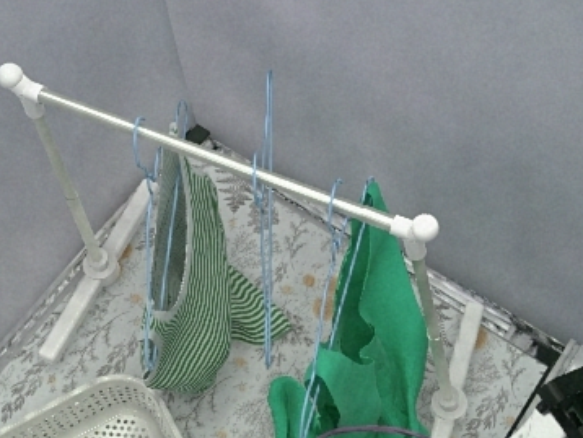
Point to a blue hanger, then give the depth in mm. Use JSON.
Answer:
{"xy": [334, 241], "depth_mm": 1308}

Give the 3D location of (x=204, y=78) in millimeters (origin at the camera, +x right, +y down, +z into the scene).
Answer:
(-141, -227, 1803)

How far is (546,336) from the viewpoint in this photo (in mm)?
1779

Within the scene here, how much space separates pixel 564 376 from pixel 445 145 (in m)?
0.374

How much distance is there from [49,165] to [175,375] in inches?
14.73

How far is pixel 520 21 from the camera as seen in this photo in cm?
118.8

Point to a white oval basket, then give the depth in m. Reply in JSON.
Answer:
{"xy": [158, 432], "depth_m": 1.708}

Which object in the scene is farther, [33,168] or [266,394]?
[266,394]

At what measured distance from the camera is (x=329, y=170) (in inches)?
70.44

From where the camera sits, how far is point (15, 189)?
5.285ft

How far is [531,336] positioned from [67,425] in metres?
0.726

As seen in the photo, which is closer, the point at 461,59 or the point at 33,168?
the point at 461,59

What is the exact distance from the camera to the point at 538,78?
1.250m

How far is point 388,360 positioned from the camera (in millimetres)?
1594

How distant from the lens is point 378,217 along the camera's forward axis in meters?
1.247

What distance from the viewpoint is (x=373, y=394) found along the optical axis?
1.466 m

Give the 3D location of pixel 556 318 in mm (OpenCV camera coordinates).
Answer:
(411, 155, 1713)

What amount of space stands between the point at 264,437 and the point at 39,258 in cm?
44.9

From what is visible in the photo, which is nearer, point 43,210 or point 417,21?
point 417,21
